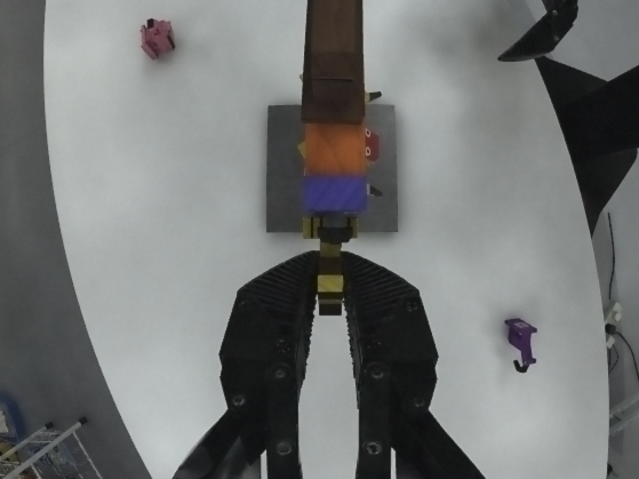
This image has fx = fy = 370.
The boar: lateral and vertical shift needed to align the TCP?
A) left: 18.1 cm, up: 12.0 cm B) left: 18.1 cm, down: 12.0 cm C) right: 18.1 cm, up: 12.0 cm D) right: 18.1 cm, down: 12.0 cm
A
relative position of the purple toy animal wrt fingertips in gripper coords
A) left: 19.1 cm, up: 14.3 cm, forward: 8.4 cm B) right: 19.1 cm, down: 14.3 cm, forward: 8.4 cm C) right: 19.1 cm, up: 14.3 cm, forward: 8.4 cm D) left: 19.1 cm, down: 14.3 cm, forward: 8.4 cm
B
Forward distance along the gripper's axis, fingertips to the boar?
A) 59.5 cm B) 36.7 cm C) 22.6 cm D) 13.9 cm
C
